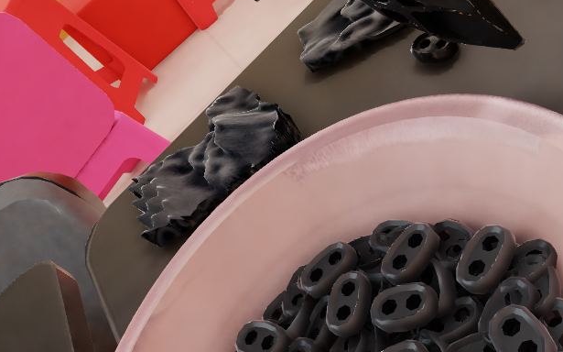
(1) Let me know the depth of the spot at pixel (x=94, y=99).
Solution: 146.6 cm
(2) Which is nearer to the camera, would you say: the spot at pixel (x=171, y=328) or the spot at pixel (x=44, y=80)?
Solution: the spot at pixel (x=171, y=328)
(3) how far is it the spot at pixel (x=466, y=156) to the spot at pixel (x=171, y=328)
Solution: 11.8 cm
